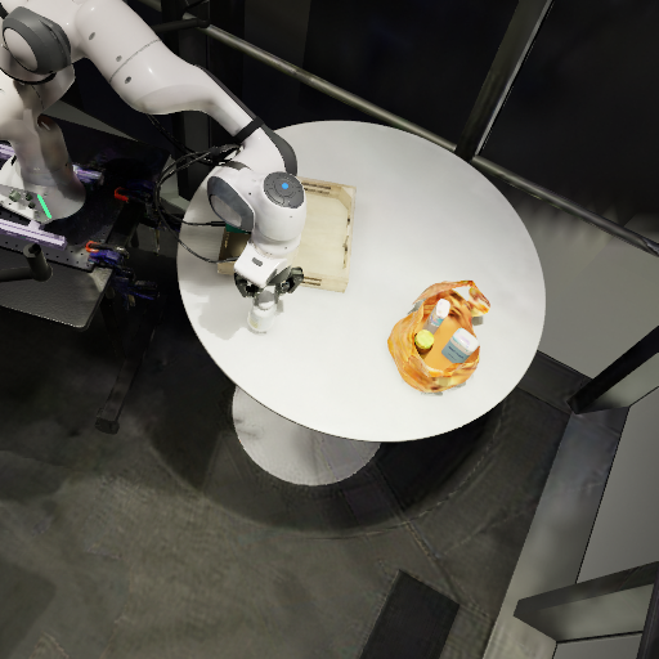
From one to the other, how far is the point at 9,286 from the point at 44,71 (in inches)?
25.47

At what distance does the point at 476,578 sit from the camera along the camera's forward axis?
2.312 m

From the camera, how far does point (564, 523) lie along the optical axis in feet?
8.010

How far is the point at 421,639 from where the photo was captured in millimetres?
2188

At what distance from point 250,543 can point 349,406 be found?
1.081 meters

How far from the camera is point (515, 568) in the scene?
2336mm

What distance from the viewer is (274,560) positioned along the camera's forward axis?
7.360 ft

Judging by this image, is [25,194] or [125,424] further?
[125,424]

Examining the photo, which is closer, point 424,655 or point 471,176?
point 471,176

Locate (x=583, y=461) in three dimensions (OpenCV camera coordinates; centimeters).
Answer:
(101.3, 52.5, 257.4)

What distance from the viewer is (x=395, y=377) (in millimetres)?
1455

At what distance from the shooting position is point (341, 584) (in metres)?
2.236

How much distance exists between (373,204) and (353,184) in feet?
0.254

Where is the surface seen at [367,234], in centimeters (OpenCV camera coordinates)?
(9.5, -23.8, 162.4)

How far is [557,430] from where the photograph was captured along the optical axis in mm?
2639

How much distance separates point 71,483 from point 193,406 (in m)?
0.501

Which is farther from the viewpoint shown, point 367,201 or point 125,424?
point 125,424
